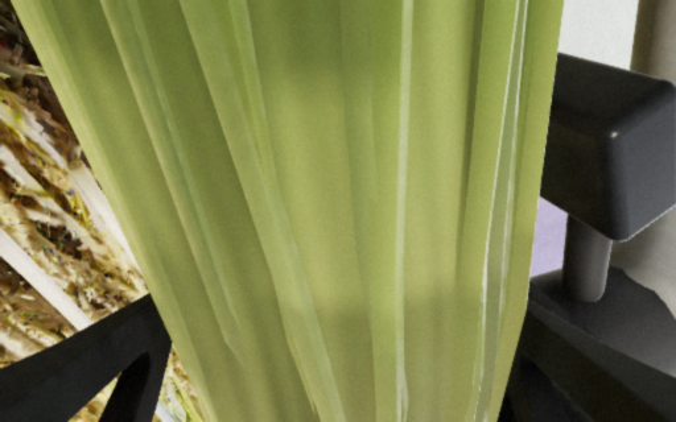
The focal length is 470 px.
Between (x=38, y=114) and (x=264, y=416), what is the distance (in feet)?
0.651

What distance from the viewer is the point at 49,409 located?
0.233ft

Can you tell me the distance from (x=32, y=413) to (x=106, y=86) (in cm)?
4.7

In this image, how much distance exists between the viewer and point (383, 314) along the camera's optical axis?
6.7 centimetres

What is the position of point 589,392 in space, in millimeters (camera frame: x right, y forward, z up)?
(41, 78, -30)

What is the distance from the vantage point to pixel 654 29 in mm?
251

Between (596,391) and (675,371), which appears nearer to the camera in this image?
(596,391)

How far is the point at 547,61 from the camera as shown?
0.232 ft

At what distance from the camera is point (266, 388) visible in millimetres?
83

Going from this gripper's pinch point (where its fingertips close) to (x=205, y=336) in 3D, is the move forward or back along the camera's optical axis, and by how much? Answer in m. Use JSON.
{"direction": "back", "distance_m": 0.033}

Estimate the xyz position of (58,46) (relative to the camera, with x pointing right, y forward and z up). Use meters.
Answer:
(-0.036, 0.061, 0.021)

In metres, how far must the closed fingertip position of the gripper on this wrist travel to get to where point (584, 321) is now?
0.094

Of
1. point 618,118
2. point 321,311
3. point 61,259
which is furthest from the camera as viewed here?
point 61,259

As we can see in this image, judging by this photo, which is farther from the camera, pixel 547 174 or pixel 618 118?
pixel 547 174

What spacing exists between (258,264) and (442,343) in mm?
35

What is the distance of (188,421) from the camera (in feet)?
1.096

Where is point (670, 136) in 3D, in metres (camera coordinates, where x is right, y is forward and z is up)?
(0.080, 0.114, 0.018)

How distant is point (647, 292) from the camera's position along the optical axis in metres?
0.171

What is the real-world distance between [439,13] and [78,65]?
47 millimetres

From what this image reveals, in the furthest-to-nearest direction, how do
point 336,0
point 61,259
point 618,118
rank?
point 61,259 → point 618,118 → point 336,0

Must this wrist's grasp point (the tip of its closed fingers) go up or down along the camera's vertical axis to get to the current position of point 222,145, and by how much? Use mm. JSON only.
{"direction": "up", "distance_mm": 33}

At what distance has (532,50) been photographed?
2.83 inches

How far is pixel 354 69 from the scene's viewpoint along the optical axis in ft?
0.168

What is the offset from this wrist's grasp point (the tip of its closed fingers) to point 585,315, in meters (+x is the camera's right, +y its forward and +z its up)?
(0.085, 0.043, -0.011)

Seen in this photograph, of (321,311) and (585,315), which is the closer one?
(321,311)
